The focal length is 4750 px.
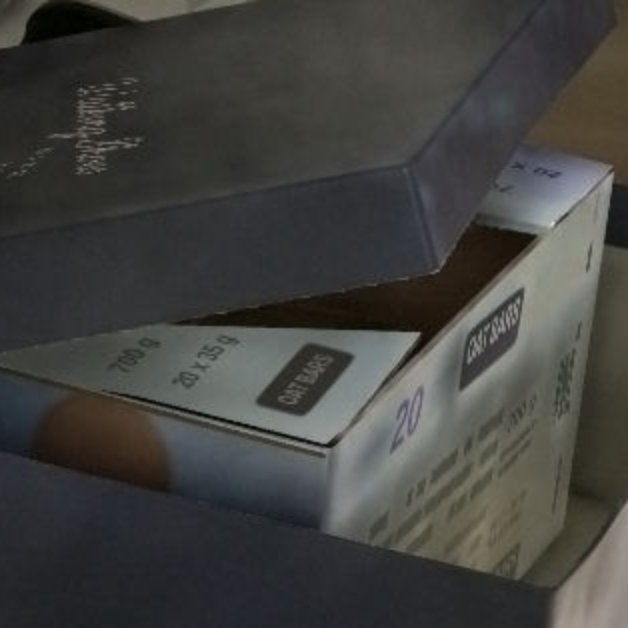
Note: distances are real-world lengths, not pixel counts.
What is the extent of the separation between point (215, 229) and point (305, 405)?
0.065m

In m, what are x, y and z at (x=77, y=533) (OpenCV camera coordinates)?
(-0.067, 0.062, 1.342)

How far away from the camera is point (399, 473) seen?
139.5cm

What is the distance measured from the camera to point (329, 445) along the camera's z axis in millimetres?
1327

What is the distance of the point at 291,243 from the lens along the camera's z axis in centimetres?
130.9

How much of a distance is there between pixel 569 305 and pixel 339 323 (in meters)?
0.087

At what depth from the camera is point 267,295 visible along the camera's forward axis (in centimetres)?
131.3

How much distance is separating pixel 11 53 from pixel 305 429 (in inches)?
13.35

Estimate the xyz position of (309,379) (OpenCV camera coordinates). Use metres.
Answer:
(-0.001, 0.019, 1.361)

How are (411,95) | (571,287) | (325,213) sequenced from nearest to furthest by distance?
(325,213)
(411,95)
(571,287)

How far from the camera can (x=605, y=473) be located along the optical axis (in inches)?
63.80

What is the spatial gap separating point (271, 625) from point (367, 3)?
30.8cm

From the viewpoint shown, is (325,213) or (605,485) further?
(605,485)

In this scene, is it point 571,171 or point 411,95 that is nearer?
point 411,95

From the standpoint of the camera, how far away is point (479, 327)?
143.8cm

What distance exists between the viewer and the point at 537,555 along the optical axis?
61.95 inches

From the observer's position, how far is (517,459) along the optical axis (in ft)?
4.983
